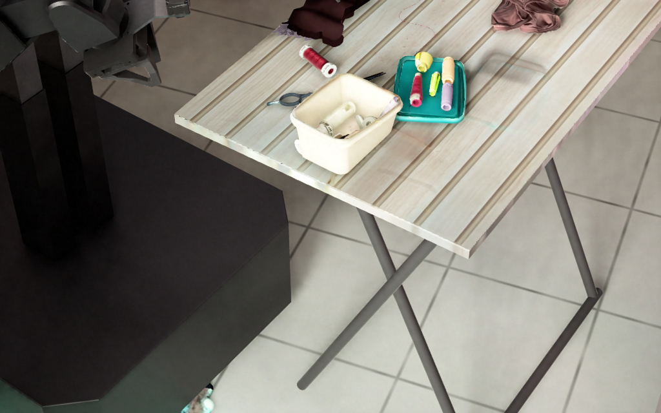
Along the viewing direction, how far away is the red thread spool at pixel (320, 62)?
Approx. 5.7 ft.
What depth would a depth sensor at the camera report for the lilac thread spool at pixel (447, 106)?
Approx. 5.5 ft.
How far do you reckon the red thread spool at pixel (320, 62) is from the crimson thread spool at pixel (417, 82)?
Approx. 0.5 ft.
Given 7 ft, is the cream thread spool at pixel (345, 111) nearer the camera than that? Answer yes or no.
Yes.
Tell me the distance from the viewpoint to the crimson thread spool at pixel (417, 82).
Approx. 5.5 ft.
